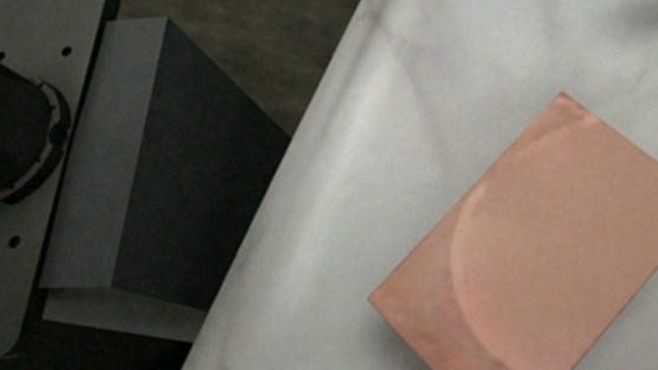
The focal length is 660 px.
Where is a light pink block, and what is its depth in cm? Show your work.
Pixel: (589, 211)
Opposite edges: (459, 199), (609, 326)
Span in the image = sqrt((609 - 459)^2 + (326 - 199)^2) = 197 px
True span ≈ 6.0 cm
Distance = focal length * true span / span in the image = 660 * 6.0 / 197 = 20.1 cm
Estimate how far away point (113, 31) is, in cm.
35.5
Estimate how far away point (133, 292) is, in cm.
31.1
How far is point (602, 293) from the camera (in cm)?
20.2
